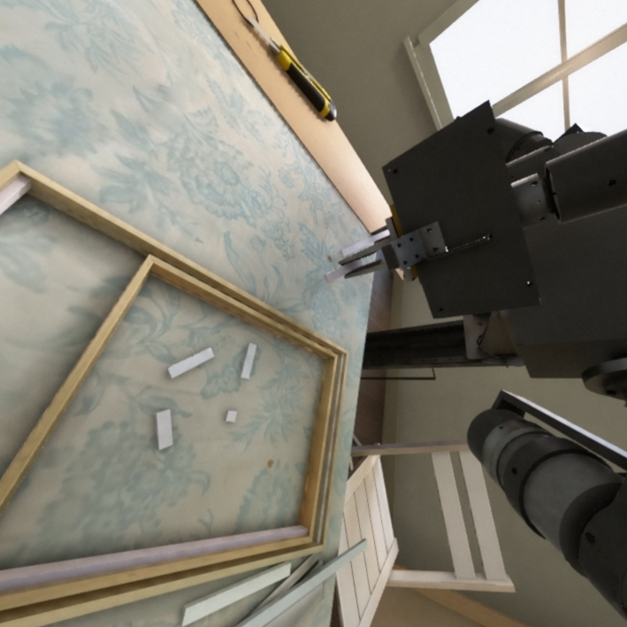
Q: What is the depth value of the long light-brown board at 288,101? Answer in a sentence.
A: The long light-brown board at 288,101 sits about 430 millimetres away.
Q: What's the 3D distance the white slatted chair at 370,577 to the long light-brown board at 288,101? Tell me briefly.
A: Roughly 1375 millimetres in a straight line.
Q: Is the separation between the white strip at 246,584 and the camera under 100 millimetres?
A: no
